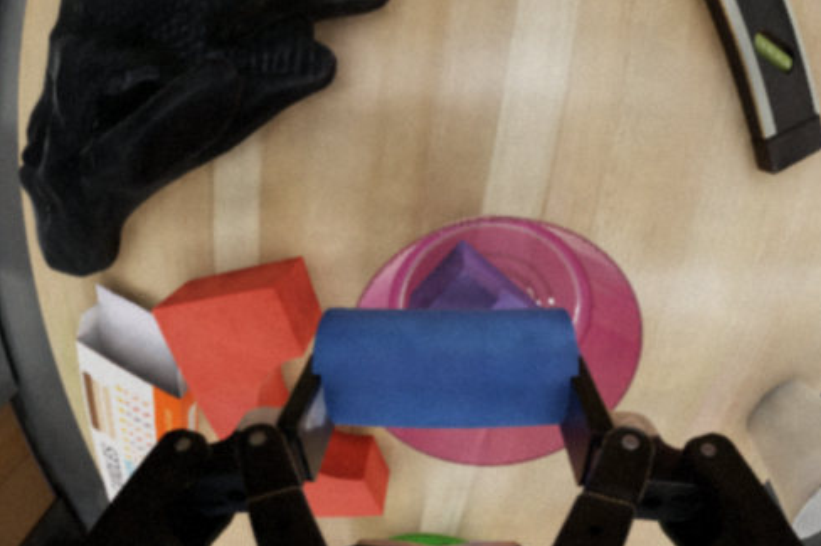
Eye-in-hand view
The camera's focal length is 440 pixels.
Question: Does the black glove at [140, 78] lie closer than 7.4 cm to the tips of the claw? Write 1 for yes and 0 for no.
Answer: 0

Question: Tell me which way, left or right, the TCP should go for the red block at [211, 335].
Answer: Left

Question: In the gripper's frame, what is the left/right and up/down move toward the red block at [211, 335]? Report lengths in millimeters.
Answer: Left by 109 mm and down by 14 mm

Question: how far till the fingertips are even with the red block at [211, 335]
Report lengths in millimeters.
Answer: About 34 mm

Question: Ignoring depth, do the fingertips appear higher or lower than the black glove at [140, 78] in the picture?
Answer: Lower

